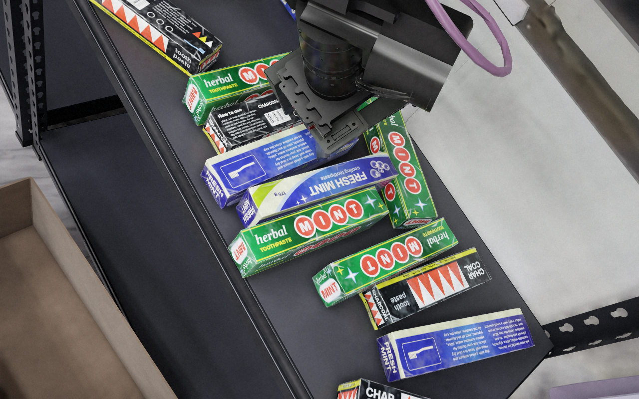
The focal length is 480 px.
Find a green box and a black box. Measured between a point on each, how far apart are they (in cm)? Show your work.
Green box: pixel (275, 234), depth: about 48.9 cm
Black box: pixel (383, 294), depth: about 52.4 cm
Gap in the image plane: about 13.3 cm
Depth gap = 52.4 - 48.9 = 3.5 cm
Distance = sqrt(gap in the image plane^2 + depth gap^2) = sqrt(13.3^2 + 3.5^2) = 13.8 cm
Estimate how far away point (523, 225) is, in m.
0.65
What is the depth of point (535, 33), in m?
0.56
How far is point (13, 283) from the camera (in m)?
1.03
